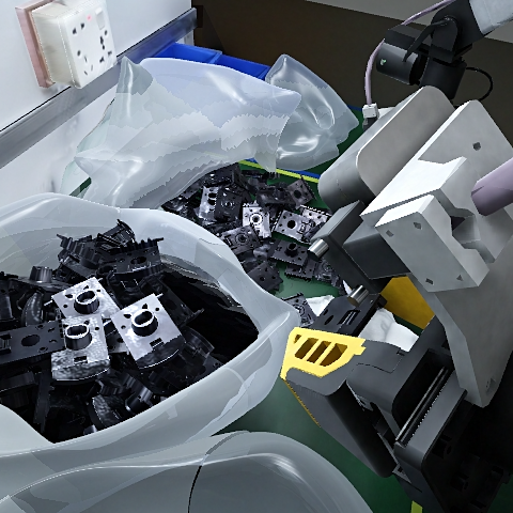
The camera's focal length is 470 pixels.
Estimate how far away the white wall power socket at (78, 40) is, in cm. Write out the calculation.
True span ≈ 9.1 cm
Opposite edges: (42, 52), (110, 31)
Apparent span = √((110 − 42)² + (52 − 31)²) = 71 px
Distance = focal length × true span / apparent span = 470 × 9.1 / 71 = 60.2 cm
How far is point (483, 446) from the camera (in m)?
0.15
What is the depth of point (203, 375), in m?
0.39
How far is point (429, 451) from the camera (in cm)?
12.6
